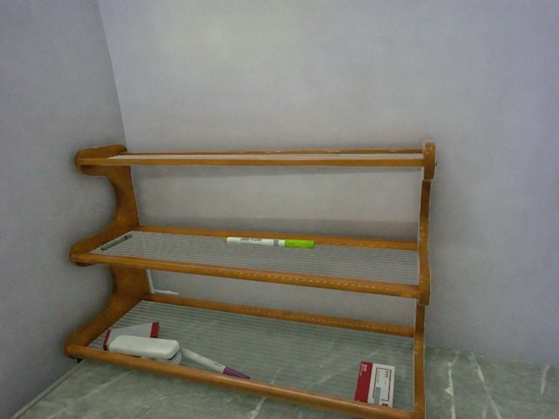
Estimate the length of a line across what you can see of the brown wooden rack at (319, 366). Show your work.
Real span ≈ 31.9 cm
Edge pixels: (244, 393), (254, 149)
Apparent span = sqrt((254 - 244)^2 + (393 - 149)^2) = 244 px
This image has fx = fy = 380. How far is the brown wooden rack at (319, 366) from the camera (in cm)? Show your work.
Depth = focal length * real span / apparent span = 380 * 31.9 / 244 = 49.7 cm
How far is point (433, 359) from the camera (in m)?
0.542
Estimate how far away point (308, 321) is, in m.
0.608
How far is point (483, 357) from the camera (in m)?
0.542
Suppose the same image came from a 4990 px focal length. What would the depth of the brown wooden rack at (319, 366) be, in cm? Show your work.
Depth = focal length * real span / apparent span = 4990 * 31.9 / 244 = 652.4 cm
